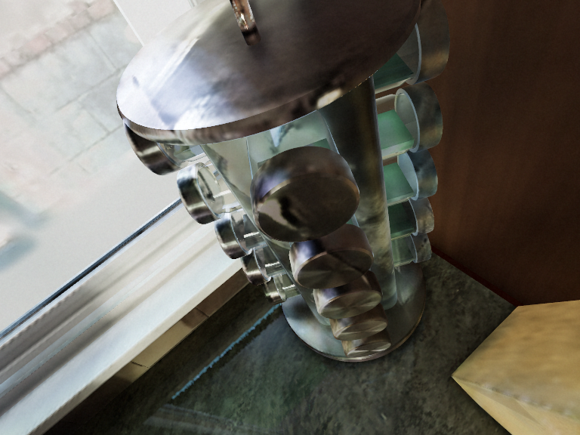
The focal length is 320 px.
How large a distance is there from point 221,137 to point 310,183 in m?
0.039

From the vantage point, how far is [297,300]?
0.410 m

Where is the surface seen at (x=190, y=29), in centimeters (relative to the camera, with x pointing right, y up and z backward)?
(-5.6, 10.6, -18.1)

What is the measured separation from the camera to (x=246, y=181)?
0.609 ft

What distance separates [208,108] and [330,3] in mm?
76

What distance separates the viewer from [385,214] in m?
0.238

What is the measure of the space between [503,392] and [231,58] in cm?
28.2

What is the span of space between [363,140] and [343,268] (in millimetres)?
72

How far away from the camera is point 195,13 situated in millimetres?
200

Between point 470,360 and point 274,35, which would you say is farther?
point 470,360

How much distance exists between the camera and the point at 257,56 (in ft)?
0.454

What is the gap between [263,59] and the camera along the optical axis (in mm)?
136

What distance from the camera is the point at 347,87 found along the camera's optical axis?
12.1 centimetres

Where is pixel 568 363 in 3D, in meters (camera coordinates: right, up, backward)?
(0.180, -0.094, -0.209)

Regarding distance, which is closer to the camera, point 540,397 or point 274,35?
point 274,35

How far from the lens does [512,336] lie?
0.292 metres

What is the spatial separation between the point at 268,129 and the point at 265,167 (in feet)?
0.051

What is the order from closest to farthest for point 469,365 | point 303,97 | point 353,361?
point 303,97 < point 469,365 < point 353,361

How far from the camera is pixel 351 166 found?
190 mm

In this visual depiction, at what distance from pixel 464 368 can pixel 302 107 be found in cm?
31.1

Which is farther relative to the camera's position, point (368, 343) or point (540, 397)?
point (368, 343)

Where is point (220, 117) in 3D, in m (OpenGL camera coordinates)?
(-0.027, 0.039, -0.125)

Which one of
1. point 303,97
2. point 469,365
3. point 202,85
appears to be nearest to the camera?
point 303,97
